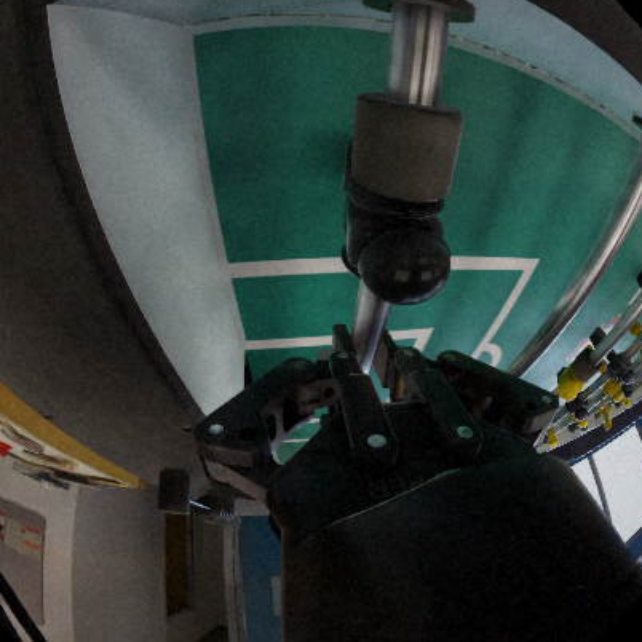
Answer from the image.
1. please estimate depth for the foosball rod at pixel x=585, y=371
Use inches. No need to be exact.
10 inches.
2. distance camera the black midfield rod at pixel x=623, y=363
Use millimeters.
284 millimeters.
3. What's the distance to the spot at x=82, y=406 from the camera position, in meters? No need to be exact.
0.11 meters.
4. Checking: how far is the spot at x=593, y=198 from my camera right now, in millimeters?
176 millimeters.
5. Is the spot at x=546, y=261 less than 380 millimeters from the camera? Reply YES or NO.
YES.
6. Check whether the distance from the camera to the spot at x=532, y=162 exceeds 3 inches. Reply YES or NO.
YES.
